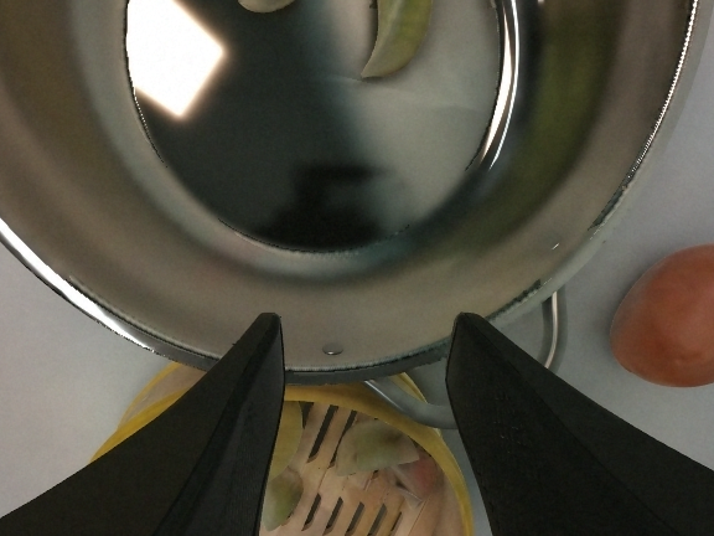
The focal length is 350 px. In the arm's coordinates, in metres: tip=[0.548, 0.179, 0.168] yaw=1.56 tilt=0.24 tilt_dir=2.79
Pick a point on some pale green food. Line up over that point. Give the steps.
Pale green food: at (396, 21)
Where the gripper would land: (332, 250)
Offset right in the image ≈ 0.026 m
Offset up in the image ≈ 0.109 m
Image right, in the arm's axes = (cos(yaw), sin(yaw)) = (cos(1.56), sin(1.56)) = (0.011, 1.000)
Image up, in the arm's axes = (-sin(yaw), cos(yaw)) = (-1.000, 0.011)
Move = offset right × image right + offset up × image up = 0.026 × (0.011, 1.000) + 0.109 × (-1.000, 0.011) = (-0.109, 0.027) m
Goal = tip + move = (0.548, 0.179) + (-0.109, 0.027) = (0.439, 0.206) m
Distance to move = √((-0.109)² + 0.027²) = 0.112 m
Lined up to begin with (within 0.02 m)? 0.112 ≥ 0.02, so no
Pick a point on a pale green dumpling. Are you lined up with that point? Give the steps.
Pale green dumpling: at (378, 444)
Where the gripper would land: (332, 250)
Offset right in the image ≈ 0.023 m
Offset up in the image ≈ -0.105 m
Image right, in the arm's axes = (cos(yaw), sin(yaw)) = (cos(1.56), sin(1.56)) = (0.011, 1.000)
Image up, in the arm's axes = (-sin(yaw), cos(yaw)) = (-1.000, 0.011)
Move = offset right × image right + offset up × image up = 0.023 × (0.011, 1.000) + (-0.105) × (-1.000, 0.011) = (0.105, 0.022) m
Goal = tip + move = (0.548, 0.179) + (0.105, 0.022) = (0.653, 0.201) m
Distance to move = √(0.105² + 0.022²) = 0.107 m
Lined up (within 0.02 m)? 0.107 ≥ 0.02, so no
